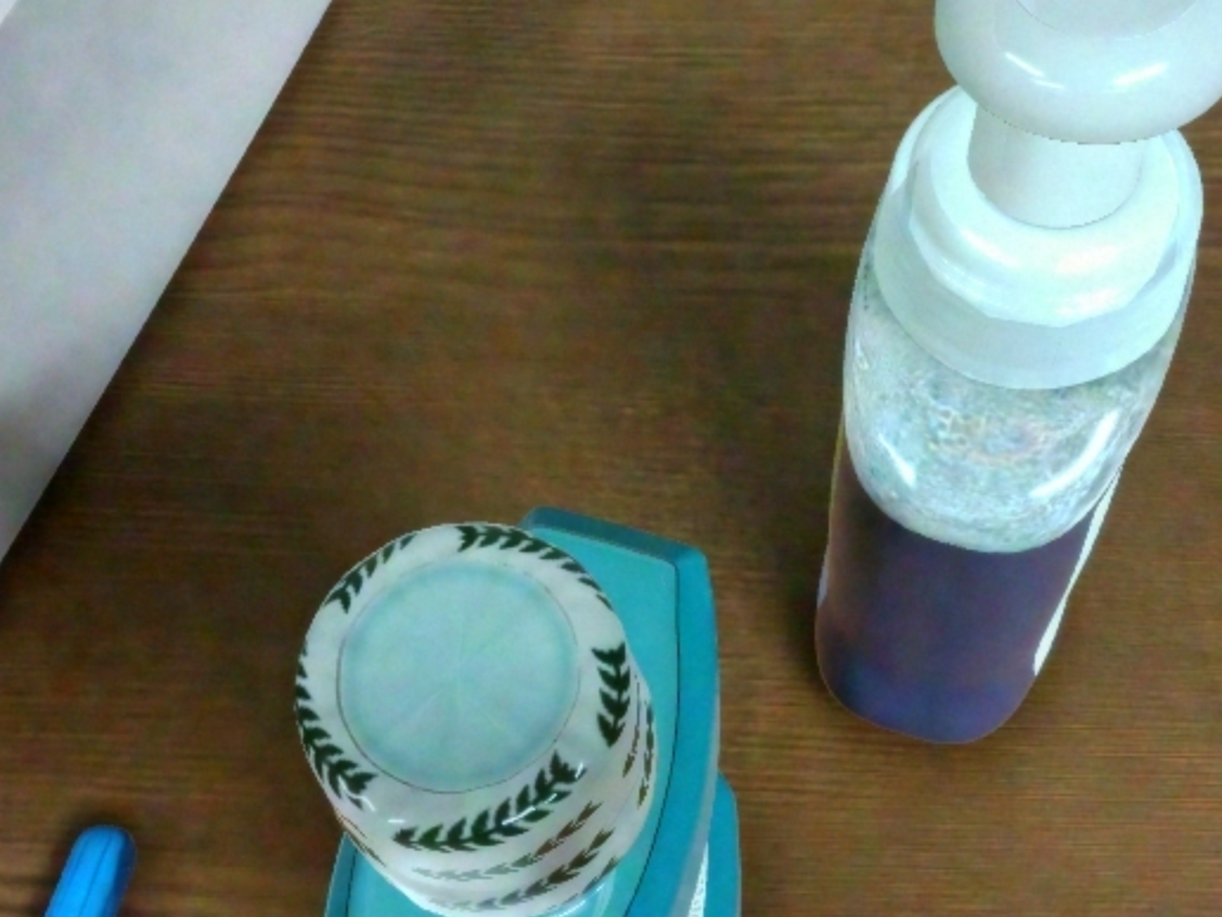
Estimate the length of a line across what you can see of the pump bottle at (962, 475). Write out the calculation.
Actual size ~ 4.0 cm
Edges: (836, 450), (1107, 504)
Size in the image = sqrt((1107 - 836)**2 + (504 - 450)**2) = 276 px
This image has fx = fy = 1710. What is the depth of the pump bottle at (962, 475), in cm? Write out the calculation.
Distance from the camera = focal length * actual size / size in the image = 1710 * 4.0 / 276 = 24.8 cm
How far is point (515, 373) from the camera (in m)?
0.369
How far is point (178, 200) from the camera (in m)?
0.381
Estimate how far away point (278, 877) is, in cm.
32.2
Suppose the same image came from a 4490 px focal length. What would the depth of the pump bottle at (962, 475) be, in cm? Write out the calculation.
Distance from the camera = focal length * actual size / size in the image = 4490 * 4.0 / 276 = 65.1 cm
